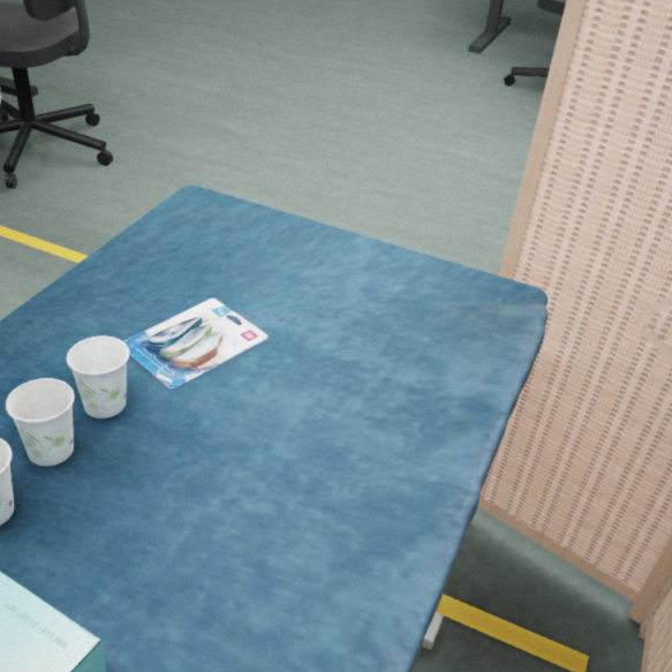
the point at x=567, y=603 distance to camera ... 169.4 centimetres
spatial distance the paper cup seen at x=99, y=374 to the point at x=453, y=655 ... 101.9 centimetres
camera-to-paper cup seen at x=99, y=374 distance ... 92.3 centimetres
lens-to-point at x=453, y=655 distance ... 158.2 centimetres
